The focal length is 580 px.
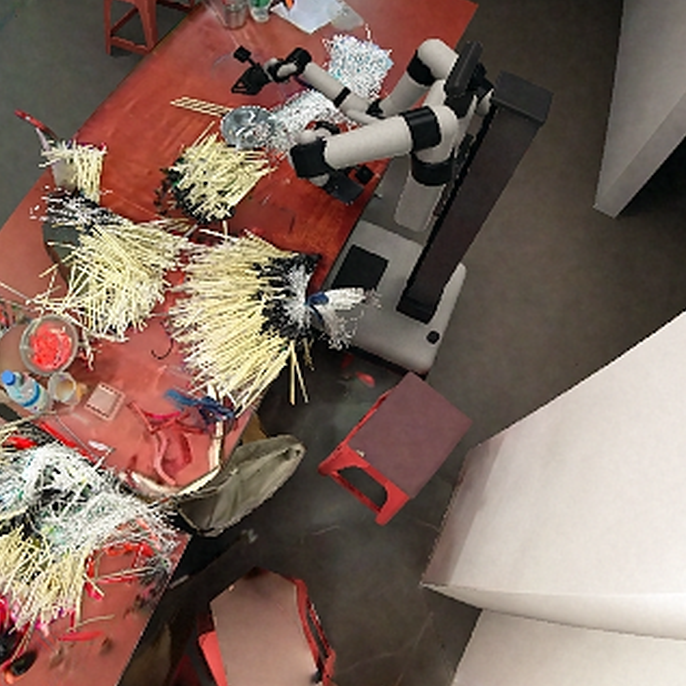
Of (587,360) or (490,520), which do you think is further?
(587,360)

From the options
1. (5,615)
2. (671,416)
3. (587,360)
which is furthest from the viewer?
(587,360)

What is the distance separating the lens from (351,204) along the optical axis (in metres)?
1.588

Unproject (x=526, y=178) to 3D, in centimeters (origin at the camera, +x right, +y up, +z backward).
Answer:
(87.5, 77.0, -255.8)

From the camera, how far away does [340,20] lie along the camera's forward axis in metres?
1.898

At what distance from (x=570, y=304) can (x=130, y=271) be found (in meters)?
1.797

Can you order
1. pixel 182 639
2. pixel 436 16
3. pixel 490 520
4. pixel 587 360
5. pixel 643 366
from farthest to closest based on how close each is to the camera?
1. pixel 587 360
2. pixel 436 16
3. pixel 182 639
4. pixel 490 520
5. pixel 643 366

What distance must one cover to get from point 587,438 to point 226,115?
4.405 feet

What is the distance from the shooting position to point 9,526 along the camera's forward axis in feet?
3.728

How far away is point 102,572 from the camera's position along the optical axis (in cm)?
118.8

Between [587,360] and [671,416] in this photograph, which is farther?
[587,360]

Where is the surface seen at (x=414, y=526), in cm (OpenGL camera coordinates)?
(24.5, -64.8, -194.7)

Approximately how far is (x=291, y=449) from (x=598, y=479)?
944 millimetres

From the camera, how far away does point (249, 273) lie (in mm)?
1425

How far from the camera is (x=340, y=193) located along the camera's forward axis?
5.225ft

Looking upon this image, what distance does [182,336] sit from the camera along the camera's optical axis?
1395 mm

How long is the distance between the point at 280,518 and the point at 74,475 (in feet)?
2.764

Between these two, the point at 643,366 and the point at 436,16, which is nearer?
the point at 643,366

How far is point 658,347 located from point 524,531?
0.525 m

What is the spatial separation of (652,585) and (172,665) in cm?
159.8

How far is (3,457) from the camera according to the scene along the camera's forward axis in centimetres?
119.5

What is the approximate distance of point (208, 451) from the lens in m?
1.323

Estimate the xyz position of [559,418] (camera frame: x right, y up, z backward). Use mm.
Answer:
(509, -187, -1295)
